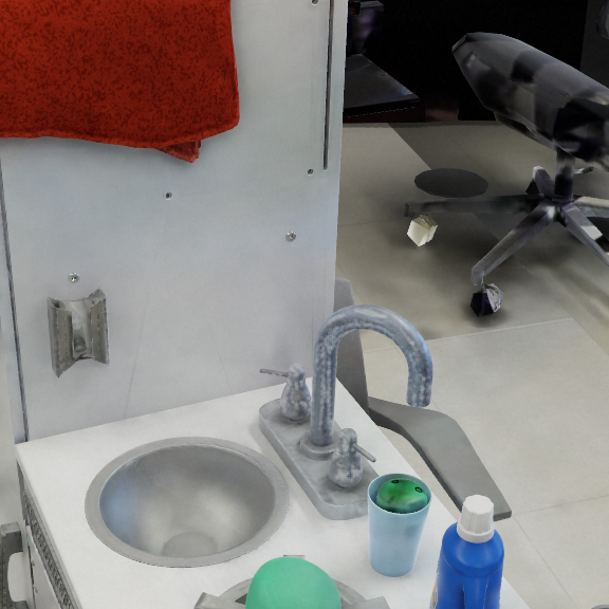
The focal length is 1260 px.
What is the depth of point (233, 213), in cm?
106.8
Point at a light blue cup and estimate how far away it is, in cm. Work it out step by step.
Position in the image: (391, 534)
Edges: (400, 472), (400, 576)
Span in the image = 576 - 472 = 104 px
Actual span ~ 7.8 cm
Depth = focal length * actual span / span in the image = 1260 * 7.8 / 104 = 94.5 cm
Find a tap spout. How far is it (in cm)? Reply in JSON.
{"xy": [395, 329], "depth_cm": 97.5}
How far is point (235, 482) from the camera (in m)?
1.088
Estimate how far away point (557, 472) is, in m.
2.497
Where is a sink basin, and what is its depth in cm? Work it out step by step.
Position in the image: (174, 500)
Edges: (84, 502), (289, 502)
Span in the image = 289 - 84 = 205 px
Actual span ~ 16.5 cm
Depth = focal length * actual span / span in the image = 1260 * 16.5 / 205 = 101.4 cm
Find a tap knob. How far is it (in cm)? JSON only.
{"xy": [352, 468], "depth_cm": 101.3}
